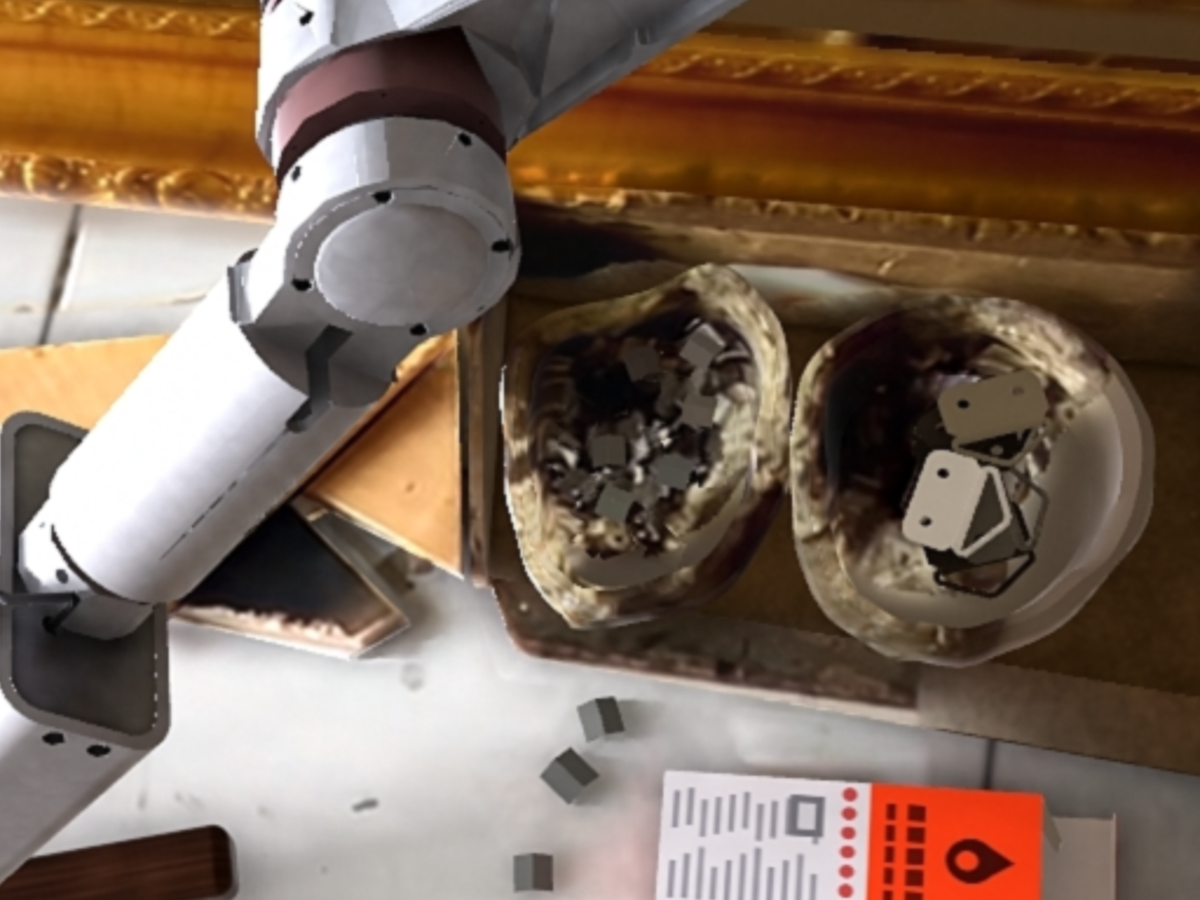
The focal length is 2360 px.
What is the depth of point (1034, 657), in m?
0.66
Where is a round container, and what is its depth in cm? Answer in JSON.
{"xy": [861, 458], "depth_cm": 66.1}
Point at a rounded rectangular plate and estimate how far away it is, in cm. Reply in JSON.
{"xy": [990, 406], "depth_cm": 64.7}
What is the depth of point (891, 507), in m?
0.65
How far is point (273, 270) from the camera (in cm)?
45.8
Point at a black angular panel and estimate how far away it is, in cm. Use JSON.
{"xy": [268, 596], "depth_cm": 70.1}
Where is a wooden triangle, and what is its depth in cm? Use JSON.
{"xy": [378, 476], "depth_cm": 70.4}
